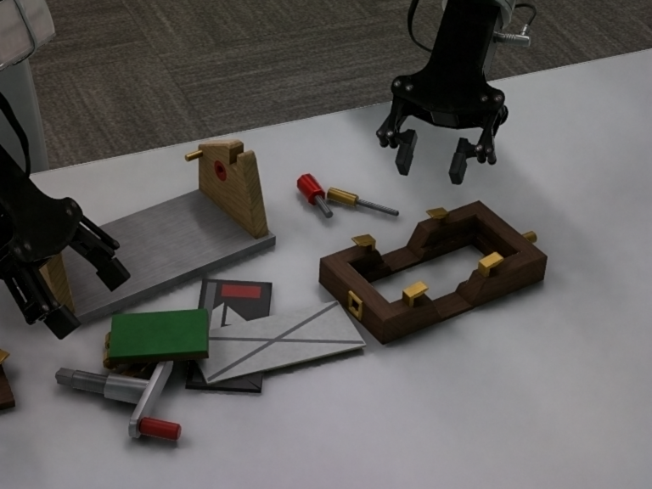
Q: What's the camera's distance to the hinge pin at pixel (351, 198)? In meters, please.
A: 1.271
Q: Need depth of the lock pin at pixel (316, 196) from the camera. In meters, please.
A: 1.267
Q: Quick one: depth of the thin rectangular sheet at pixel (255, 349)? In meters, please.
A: 1.114
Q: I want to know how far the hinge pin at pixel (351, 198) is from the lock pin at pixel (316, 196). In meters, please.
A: 0.031
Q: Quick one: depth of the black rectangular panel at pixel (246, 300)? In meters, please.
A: 1.164
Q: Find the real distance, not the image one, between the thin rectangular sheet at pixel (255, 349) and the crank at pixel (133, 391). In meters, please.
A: 0.103
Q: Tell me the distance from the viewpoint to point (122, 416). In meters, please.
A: 1.061
